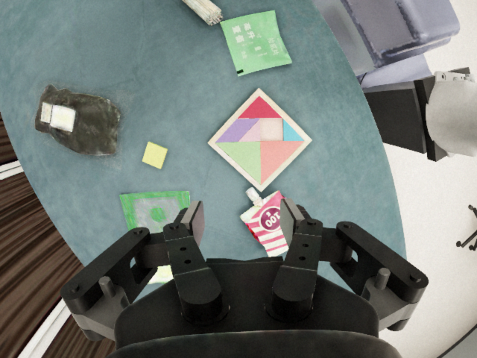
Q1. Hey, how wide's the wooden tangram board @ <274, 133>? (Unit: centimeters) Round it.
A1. 12

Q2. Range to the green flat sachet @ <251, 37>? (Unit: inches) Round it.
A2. 12

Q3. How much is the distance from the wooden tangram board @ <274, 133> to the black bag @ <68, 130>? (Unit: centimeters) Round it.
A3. 36

